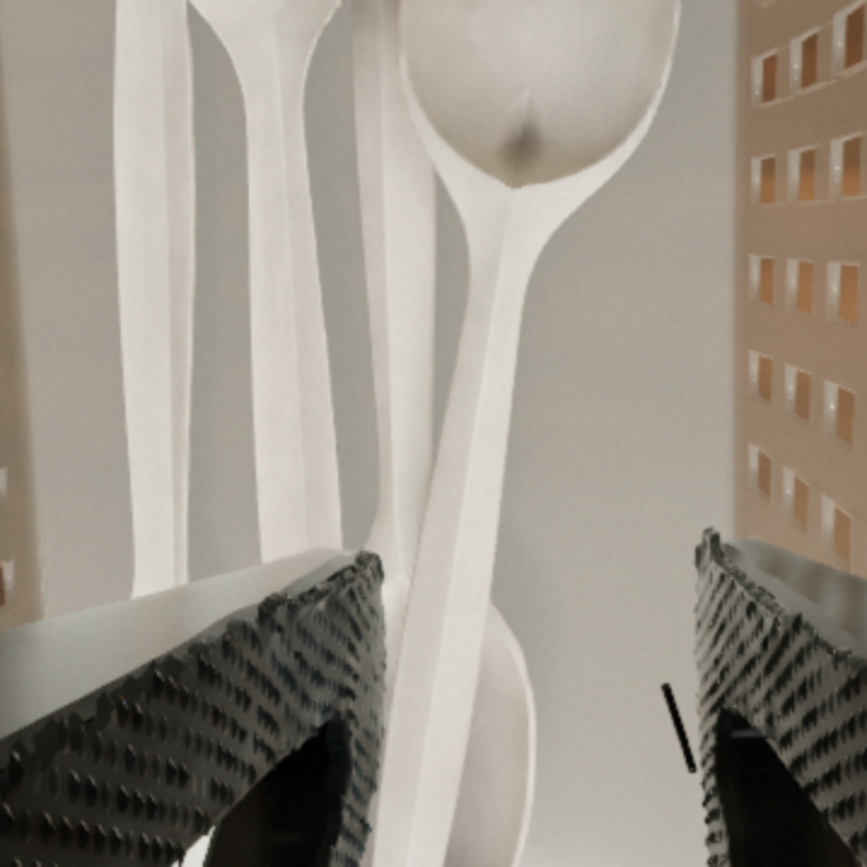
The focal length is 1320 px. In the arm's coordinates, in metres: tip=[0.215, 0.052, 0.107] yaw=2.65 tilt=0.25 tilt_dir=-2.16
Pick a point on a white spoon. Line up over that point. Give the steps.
White spoon: pixel (532, 146)
Where the gripper would land: (527, 434)
Error right in the image ≈ 0.001 m
Error up in the image ≈ 0.041 m
Image right, in the arm's axes = (cos(yaw), sin(yaw)) = (cos(2.65), sin(2.65)) = (-0.882, 0.472)
Image up, in the arm's axes = (-sin(yaw), cos(yaw)) = (-0.472, -0.882)
Move = error right × image right + error up × image up = 0.001 × (-0.882, 0.472) + 0.041 × (-0.472, -0.882) = (-0.020, -0.036) m
Goal = tip + move = (0.215, 0.052) + (-0.020, -0.036) = (0.195, 0.016) m
Distance to move = √((-0.020)² + (-0.036)²) = 0.041 m
Lined up before the move (within 0.02 m)? 0.041 ≥ 0.02, so no
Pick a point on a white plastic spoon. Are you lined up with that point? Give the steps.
White plastic spoon: pixel (160, 223)
Where the gripper would land: (527, 434)
Error right in the image ≈ -0.052 m
Error up in the image ≈ 0.031 m
Image right, in the arm's axes = (cos(yaw), sin(yaw)) = (cos(2.65), sin(2.65)) = (-0.882, 0.472)
Image up, in the arm's axes = (-sin(yaw), cos(yaw)) = (-0.472, -0.882)
Move = error right × image right + error up × image up = -0.052 × (-0.882, 0.472) + 0.031 × (-0.472, -0.882) = (0.031, -0.052) m
Goal = tip + move = (0.215, 0.052) + (0.031, -0.052) = (0.246, 0.000) m
Distance to move = √(0.031² + (-0.052)²) = 0.061 m
Lined up (within 0.02 m)? 0.061 ≥ 0.02, so no
